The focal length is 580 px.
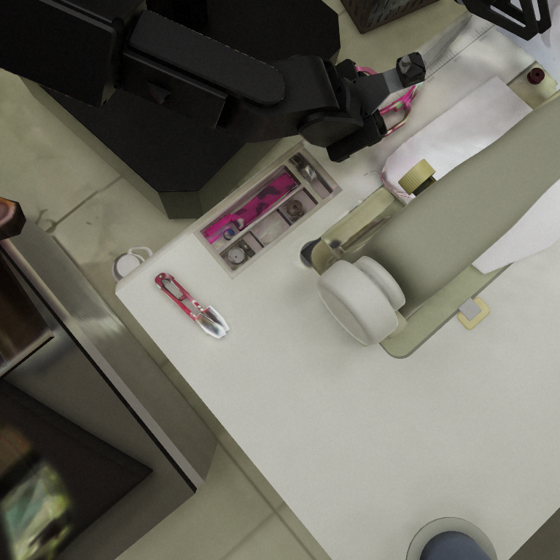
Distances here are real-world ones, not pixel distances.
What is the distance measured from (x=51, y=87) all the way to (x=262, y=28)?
3.075 feet

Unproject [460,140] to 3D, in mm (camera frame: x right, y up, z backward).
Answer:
(239, 185, -773)

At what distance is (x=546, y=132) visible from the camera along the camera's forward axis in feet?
1.781

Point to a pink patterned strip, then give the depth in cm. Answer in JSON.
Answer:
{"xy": [265, 203], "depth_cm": 75.0}

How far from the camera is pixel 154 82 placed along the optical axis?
555 mm

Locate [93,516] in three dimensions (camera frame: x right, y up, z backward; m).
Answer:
(-0.238, -0.303, -0.747)

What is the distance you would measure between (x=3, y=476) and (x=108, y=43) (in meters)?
0.533

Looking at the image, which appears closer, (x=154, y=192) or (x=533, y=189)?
(x=533, y=189)

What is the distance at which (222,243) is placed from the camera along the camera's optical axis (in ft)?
2.448

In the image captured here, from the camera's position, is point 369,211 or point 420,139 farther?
point 420,139

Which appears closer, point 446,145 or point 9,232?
point 446,145

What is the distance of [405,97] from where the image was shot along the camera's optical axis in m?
0.765

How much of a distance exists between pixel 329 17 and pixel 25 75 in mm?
1014

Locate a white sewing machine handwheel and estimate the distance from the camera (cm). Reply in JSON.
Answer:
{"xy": [367, 315], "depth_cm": 50.8}

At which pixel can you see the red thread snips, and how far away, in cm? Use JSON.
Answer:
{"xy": [210, 327], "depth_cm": 70.4}

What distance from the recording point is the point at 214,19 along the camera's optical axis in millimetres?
1356

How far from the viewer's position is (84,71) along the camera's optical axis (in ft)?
1.705

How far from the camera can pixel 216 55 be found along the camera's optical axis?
54.5cm

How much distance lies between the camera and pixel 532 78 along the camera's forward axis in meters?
0.791

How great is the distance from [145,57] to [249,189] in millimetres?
244
